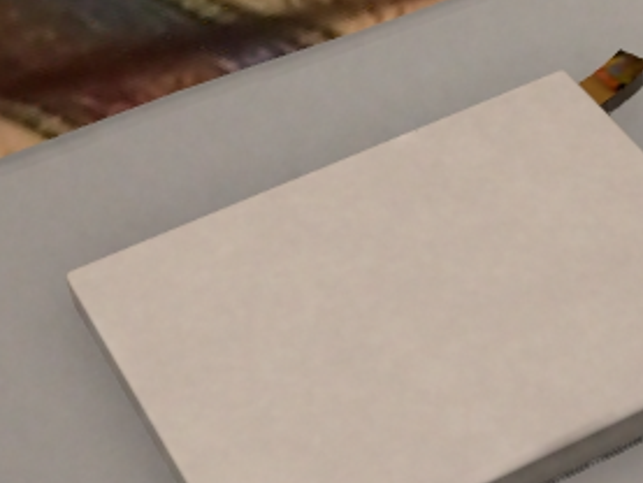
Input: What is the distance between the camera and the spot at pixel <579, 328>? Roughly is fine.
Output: 21 centimetres
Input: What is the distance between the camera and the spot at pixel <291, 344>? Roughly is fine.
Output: 21 centimetres
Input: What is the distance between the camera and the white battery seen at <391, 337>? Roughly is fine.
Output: 21 centimetres
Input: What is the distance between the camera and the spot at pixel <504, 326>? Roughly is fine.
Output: 21 centimetres
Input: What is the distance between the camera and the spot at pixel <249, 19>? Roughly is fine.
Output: 54 centimetres
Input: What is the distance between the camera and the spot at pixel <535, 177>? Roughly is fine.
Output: 23 centimetres
